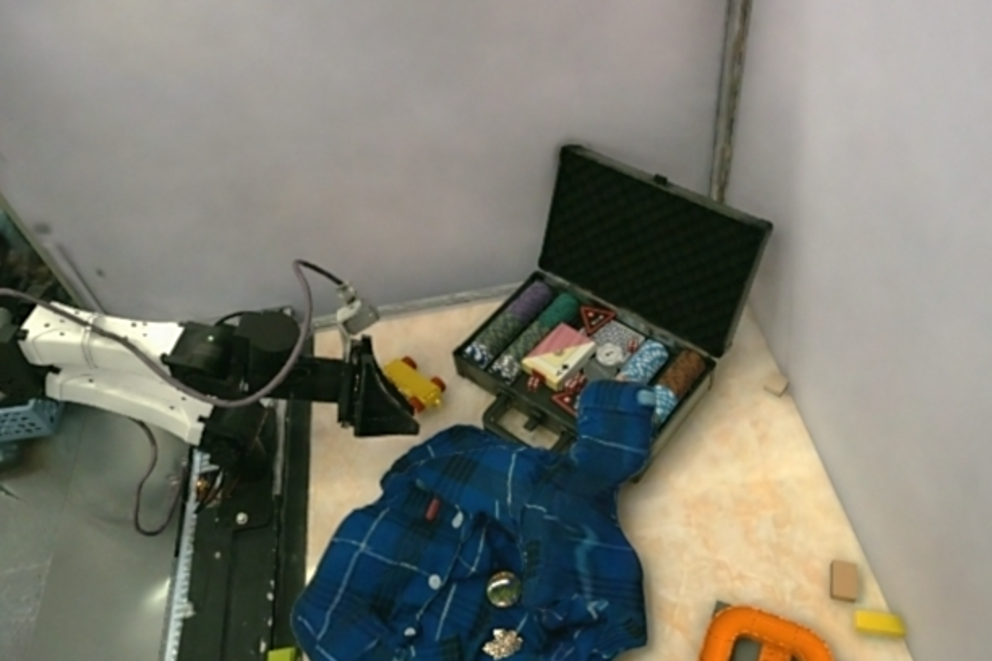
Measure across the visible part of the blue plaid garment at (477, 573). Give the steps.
Physical size: about 41.4 cm
Opposite edges: (293, 633), (620, 527)
Size in pixels = sqrt((620 - 293)^2 + (633 - 527)^2) = 344 px
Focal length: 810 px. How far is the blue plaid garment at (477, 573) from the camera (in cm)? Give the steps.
Depth = focal length * physical size / size in pixels = 810 * 41.4 / 344 = 97.5 cm
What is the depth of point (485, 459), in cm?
105.6
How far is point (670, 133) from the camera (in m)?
1.24
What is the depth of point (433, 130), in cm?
117.5
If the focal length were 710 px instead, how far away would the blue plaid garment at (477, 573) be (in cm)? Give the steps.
Depth = focal length * physical size / size in pixels = 710 * 41.4 / 344 = 85.4 cm
